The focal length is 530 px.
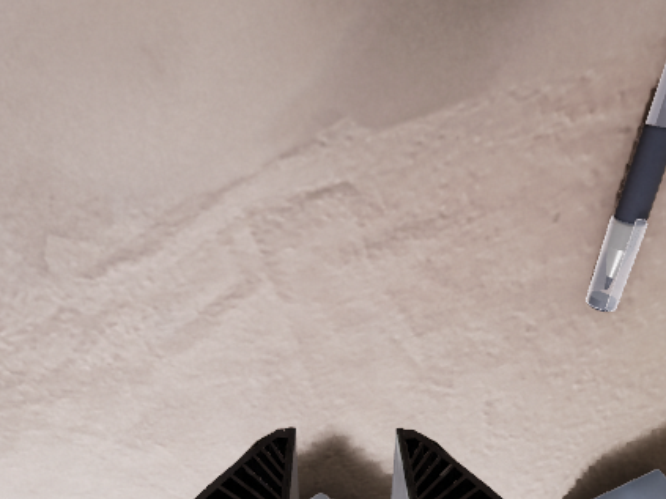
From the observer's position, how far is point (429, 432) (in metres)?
0.218

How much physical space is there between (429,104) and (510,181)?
3.9 cm

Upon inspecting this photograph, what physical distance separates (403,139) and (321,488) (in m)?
0.153

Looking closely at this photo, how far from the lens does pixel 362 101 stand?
6.64 inches

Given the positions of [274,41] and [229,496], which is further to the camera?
[274,41]

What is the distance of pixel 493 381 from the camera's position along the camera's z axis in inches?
8.22

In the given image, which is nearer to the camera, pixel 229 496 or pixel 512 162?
pixel 229 496

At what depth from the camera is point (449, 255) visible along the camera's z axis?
189 mm

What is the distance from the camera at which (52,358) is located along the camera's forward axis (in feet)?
0.664

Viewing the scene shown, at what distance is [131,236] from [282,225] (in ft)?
0.174

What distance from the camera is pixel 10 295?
0.192 meters

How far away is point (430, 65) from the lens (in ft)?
0.541

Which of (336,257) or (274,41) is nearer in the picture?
(274,41)

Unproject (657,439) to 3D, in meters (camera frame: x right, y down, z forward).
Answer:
(0.135, 0.079, 0.221)

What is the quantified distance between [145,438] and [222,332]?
0.201ft

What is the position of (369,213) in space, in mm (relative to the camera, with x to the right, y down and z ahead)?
(12, -13, 182)

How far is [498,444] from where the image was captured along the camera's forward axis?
0.723 feet
